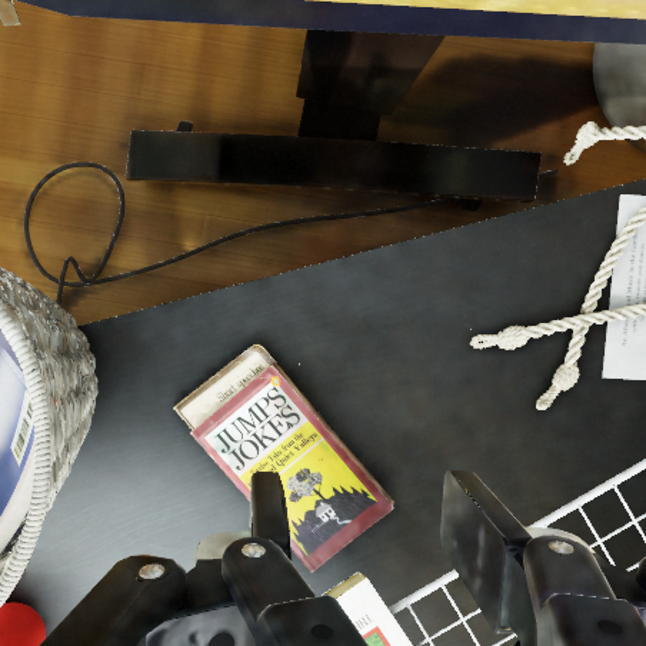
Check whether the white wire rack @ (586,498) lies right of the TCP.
yep
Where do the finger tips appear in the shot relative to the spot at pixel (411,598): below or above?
above
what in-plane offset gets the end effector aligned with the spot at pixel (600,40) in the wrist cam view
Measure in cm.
20.4 cm to the right and 18.9 cm up
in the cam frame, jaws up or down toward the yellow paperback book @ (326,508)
down
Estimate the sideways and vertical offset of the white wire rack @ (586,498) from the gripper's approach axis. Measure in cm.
20.4 cm to the right and 11.2 cm down
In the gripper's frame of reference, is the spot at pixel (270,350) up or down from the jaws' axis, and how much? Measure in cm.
5.1 cm down
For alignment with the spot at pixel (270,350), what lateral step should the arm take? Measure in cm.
0.2 cm to the left
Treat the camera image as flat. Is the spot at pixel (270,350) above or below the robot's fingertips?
above
